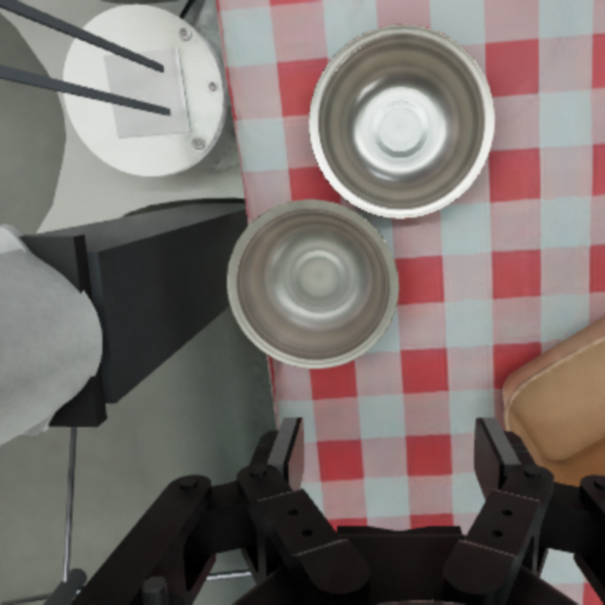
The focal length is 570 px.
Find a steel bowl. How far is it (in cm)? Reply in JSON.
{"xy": [334, 276], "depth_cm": 48.0}
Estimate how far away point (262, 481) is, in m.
0.160
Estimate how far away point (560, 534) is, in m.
0.159
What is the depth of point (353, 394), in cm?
50.6
